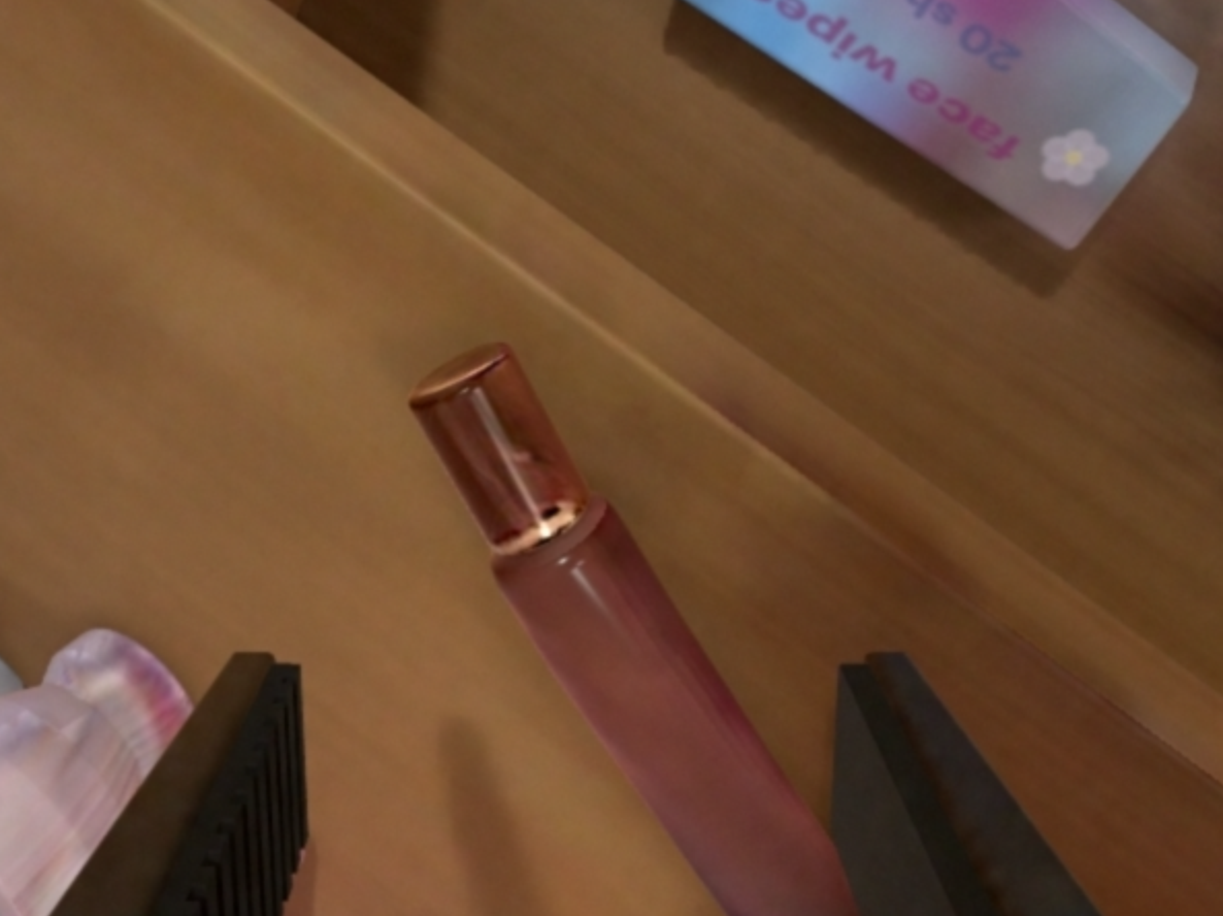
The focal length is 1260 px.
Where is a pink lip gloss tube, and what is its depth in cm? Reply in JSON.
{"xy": [679, 760], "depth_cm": 17.5}
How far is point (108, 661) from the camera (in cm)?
24.0
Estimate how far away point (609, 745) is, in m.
0.179
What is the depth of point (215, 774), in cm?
11.0
